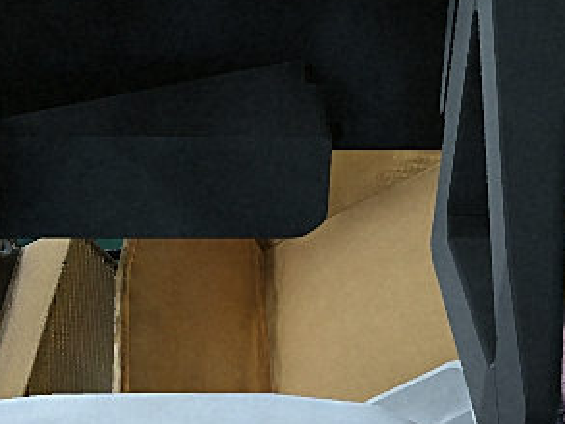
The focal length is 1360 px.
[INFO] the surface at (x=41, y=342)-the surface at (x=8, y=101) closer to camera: the surface at (x=8, y=101)
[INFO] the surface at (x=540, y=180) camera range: 6 inches
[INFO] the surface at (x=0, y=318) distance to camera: 17 inches
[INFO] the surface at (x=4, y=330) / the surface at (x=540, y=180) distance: 12 inches
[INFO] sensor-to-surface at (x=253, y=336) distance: 17 inches
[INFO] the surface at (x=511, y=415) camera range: 6 inches
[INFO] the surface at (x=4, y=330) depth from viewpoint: 17 inches
